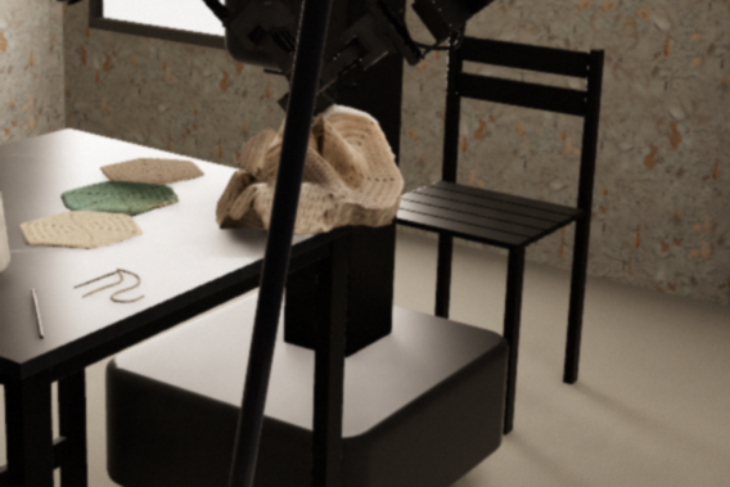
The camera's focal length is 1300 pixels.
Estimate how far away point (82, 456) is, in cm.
241.7
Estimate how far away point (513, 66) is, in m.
3.09
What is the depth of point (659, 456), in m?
2.82
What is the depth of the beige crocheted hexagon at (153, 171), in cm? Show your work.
Real span ≈ 15.7 cm
Opposite edges: (101, 171), (202, 171)
Span in pixels = 202 - 101 = 101 px
Distance = focal length · real span / span in pixels = 1300 · 15.7 / 101 = 202.1 cm
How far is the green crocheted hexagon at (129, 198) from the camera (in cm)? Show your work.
Real span ≈ 16.6 cm
Opposite edges: (61, 198), (177, 198)
Span in pixels = 177 - 61 = 116 px
Distance = focal length · real span / span in pixels = 1300 · 16.6 / 116 = 186.0 cm
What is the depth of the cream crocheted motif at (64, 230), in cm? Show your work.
Real span ≈ 15.7 cm
Opposite edges: (22, 230), (141, 230)
Span in pixels = 141 - 22 = 119 px
Distance = focal length · real span / span in pixels = 1300 · 15.7 / 119 = 171.5 cm
